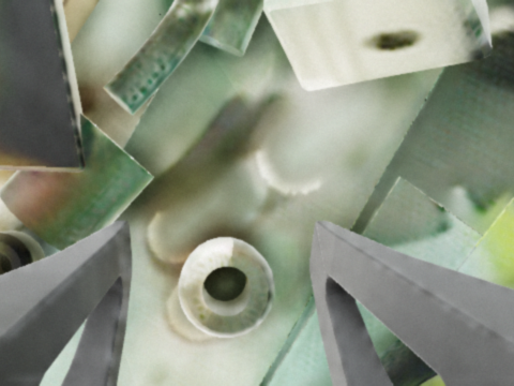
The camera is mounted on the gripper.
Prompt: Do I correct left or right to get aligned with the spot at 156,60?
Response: The spot at 156,60 lies to the gripper's left.

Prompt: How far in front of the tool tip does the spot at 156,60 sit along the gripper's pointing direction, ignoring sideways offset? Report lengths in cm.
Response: Ignoring sideways offset, the spot at 156,60 is ahead of the fingertips along the gripper's pointing direction by 1.4 centimetres.

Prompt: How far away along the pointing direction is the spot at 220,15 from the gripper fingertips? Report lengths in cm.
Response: Ignoring sideways offset, the spot at 220,15 is ahead of the fingertips along the gripper's pointing direction by 3.1 centimetres.

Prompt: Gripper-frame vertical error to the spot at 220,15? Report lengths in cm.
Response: The TCP, moving up or down in the gripper's frame to center on the spot at 220,15, needs to go 4.9 centimetres up.

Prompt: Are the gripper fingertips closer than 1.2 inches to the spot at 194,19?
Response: no

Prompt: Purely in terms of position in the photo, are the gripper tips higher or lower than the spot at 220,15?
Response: The gripper tips are lower in the photo.

